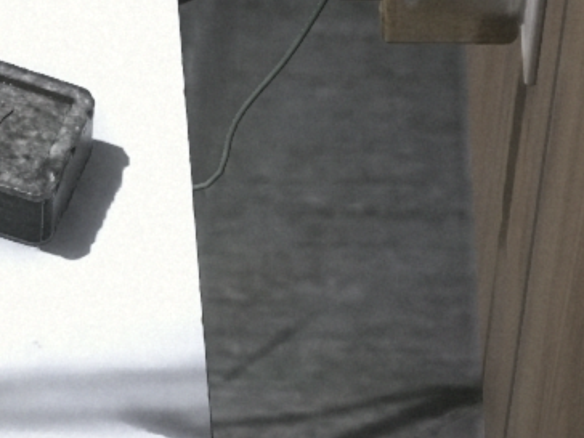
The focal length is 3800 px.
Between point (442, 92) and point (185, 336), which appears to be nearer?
point (185, 336)

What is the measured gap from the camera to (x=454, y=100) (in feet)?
7.591

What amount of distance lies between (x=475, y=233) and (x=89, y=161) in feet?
3.171

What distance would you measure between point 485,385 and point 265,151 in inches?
8.55

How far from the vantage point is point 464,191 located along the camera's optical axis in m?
2.275

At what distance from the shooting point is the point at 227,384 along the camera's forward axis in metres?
2.192

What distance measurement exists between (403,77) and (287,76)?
7.1 centimetres

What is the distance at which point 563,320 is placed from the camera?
1732 millimetres

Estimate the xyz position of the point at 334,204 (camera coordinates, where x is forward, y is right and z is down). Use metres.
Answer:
(2.267, 0.025, -0.009)

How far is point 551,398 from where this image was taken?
70.49 inches

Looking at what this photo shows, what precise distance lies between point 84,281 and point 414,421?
0.924m

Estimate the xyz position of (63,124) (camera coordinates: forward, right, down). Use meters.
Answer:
(1.275, -0.077, -0.032)

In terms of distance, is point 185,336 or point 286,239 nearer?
point 185,336

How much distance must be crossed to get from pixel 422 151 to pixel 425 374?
0.159 meters

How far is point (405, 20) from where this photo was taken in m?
1.873

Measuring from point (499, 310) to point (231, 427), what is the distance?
18.9 cm

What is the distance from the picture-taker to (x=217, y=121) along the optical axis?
7.545ft

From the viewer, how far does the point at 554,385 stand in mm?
1775

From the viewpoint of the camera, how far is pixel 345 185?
227.5 cm

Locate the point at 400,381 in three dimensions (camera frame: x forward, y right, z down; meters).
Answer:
(2.197, 0.063, 0.094)
